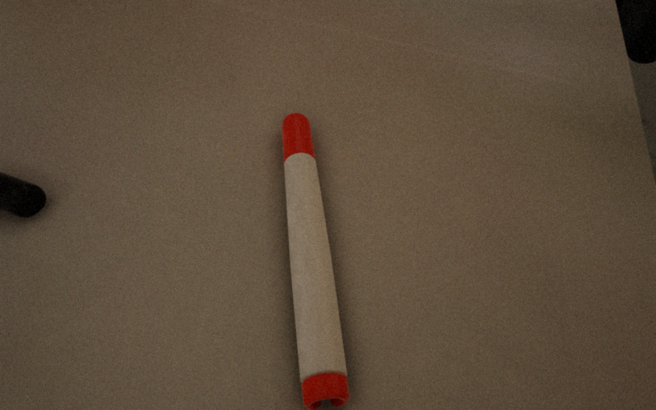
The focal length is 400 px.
Distance of the red cap at (292, 132) from the lens? Measure in millimetres. Tell me briefly. Approximately 139 mm.
Relative to the camera, is pixel (319, 322) farther off than pixel (653, 15)? Write 1 for yes and 0 for no. 0
Estimate how far from the lens the white marker at (303, 248) is. Measure in millimetres. Tell me briefly. The depth is 107 mm.
